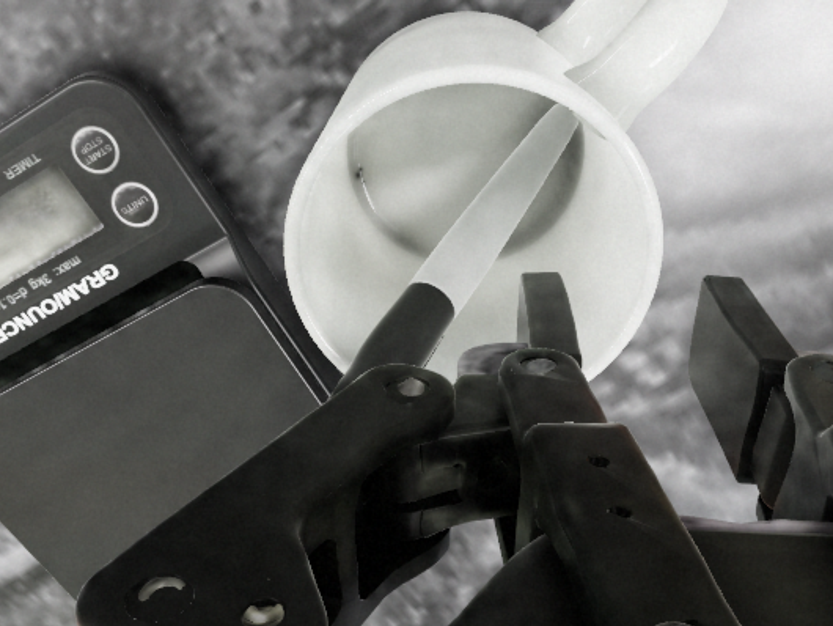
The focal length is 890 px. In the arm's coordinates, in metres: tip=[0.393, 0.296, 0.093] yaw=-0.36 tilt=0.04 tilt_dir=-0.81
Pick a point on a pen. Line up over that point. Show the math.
Pen: at (500, 208)
Going straight down, the gripper lands at: (559, 160)
Gap right in the picture ≈ -0.021 m
Gap up in the picture ≈ 0.002 m
Picture right, in the arm's axes = (cos(yaw), sin(yaw)) = (cos(-0.36), sin(-0.36)) = (0.936, -0.352)
Picture up, in the arm's axes = (-sin(yaw), cos(yaw)) = (0.352, 0.936)
Move = gap right × picture right + gap up × picture up = -0.021 × (0.936, -0.352) + 0.002 × (0.352, 0.936) = (-0.019, 0.009) m
Target = tip + move = (0.393, 0.296) + (-0.019, 0.009) = (0.374, 0.305) m
Length of the move = √((-0.019)² + 0.009²) = 0.021 m
Lined up before the move (within 0.02 m)? 0.021 ≥ 0.02, so no
